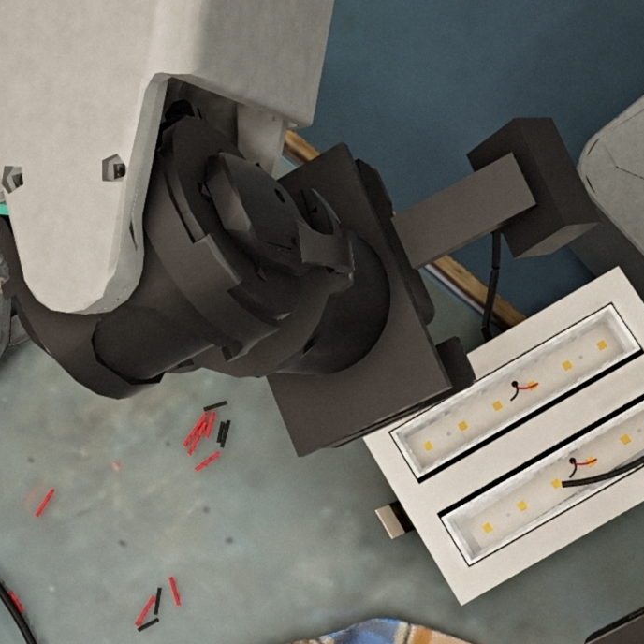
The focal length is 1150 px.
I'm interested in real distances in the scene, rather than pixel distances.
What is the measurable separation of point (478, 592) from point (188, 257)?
31.8 cm

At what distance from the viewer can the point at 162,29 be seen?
0.277 m

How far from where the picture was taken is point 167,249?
0.958 feet

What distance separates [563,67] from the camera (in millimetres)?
1493

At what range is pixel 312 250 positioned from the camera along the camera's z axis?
33.3 cm

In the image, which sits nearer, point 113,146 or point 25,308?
point 113,146

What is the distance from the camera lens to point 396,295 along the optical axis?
1.402ft

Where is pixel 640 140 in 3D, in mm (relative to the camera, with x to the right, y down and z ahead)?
(328, -186, 1213)

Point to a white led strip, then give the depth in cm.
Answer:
(523, 505), 56.6 cm

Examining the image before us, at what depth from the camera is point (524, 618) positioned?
0.585 m

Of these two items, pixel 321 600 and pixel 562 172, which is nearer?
pixel 562 172

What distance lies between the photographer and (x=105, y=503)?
2.028 ft

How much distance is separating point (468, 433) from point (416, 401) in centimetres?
16.4

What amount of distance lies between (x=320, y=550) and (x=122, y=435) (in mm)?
126

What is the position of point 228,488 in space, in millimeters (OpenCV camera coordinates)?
(-50, 89, 613)

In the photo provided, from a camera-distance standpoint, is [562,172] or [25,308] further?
[562,172]

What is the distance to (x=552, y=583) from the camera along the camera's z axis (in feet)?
1.926

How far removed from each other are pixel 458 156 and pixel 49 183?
1.229 m
